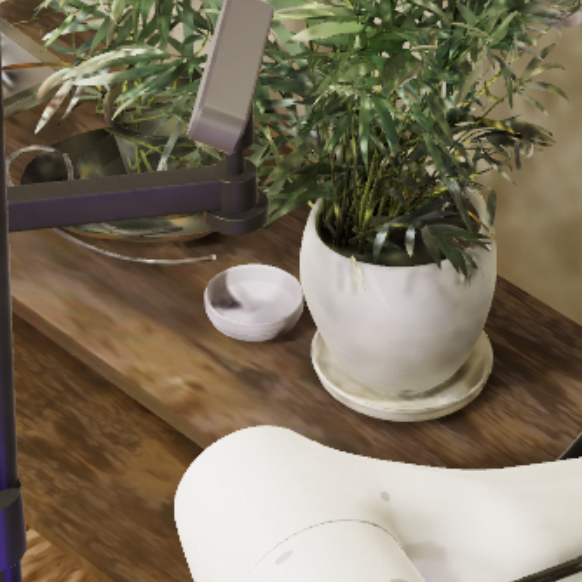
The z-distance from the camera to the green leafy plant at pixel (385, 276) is 8.7ft.
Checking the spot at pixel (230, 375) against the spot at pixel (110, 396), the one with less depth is the spot at pixel (230, 375).
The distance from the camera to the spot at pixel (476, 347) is 9.2ft.
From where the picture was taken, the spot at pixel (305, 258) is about 8.8ft away.
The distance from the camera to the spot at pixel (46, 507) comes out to 10.2ft.
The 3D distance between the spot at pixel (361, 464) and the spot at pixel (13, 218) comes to 1.8ft.
